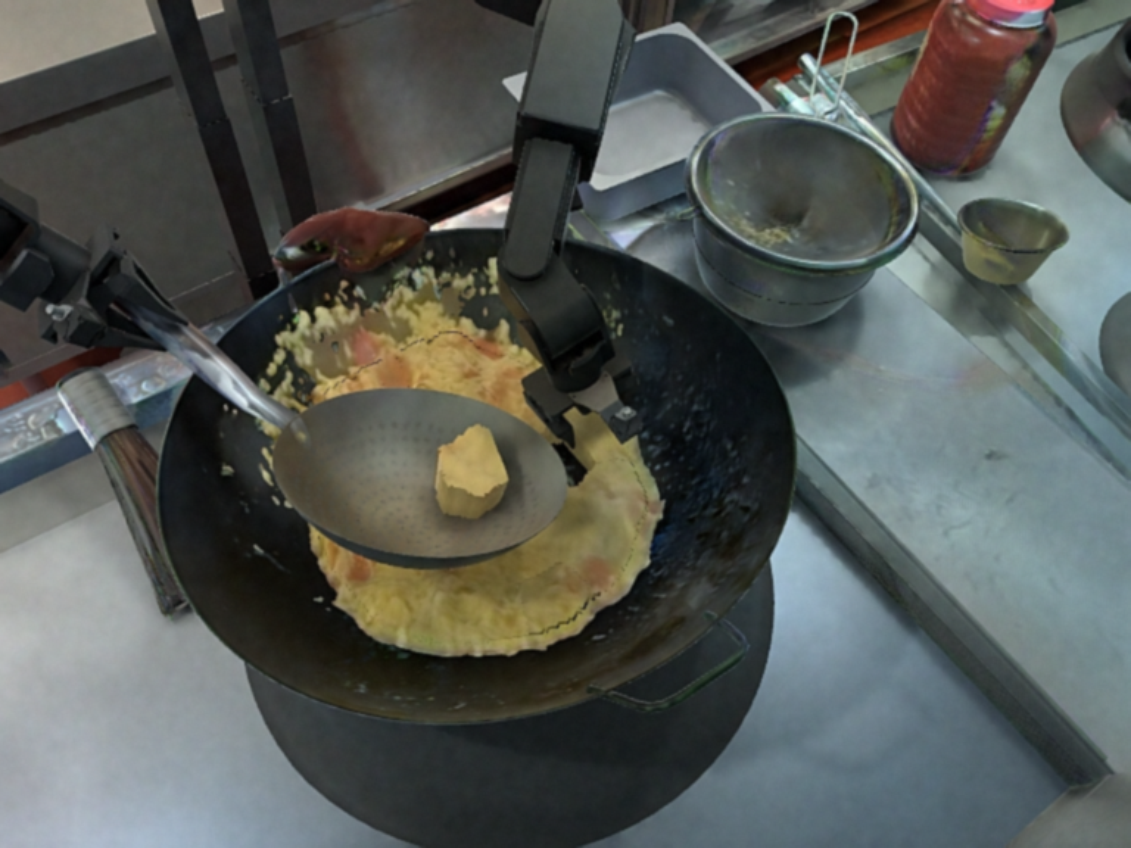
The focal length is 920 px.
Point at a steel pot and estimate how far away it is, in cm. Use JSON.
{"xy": [762, 277], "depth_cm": 112.8}
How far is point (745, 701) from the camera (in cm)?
99.4
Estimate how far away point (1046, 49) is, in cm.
131.8
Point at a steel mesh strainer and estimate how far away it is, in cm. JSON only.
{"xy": [840, 199], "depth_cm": 123.3}
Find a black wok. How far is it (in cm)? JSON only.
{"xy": [720, 424], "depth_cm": 95.9}
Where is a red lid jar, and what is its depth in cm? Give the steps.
Pixel: (980, 71)
Endpoints: (933, 172), (997, 23)
Span in the image = sqrt((997 - 933)**2 + (172 - 23)**2) = 162 px
Physical span ~ 23.8 cm
Depth = focal length * physical span / span in the image = 920 * 23.8 / 162 = 135.2 cm
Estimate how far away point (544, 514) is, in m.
0.862
